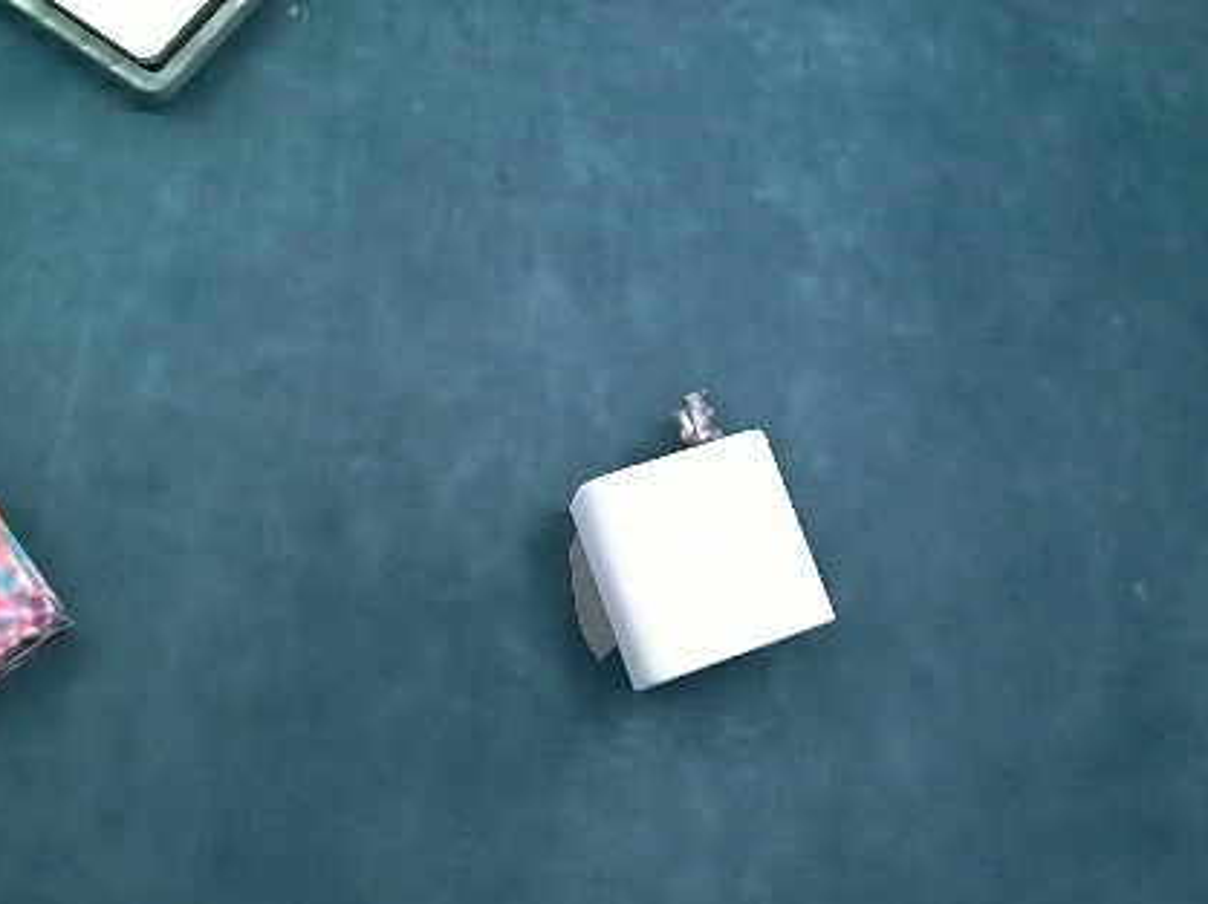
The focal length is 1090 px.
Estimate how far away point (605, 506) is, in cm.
26.1
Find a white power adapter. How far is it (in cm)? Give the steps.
Location: (657, 561)
Endpoints: (572, 580), (788, 497)
Size in pixels = sqrt((788 - 572)^2 + (580 - 497)^2) = 231 px
Physical size ≈ 6.0 cm
Depth = focal length * physical size / size in pixels = 1090 * 6.0 / 231 = 28.3 cm
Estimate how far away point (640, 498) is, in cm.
26.3
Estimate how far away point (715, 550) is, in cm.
26.3
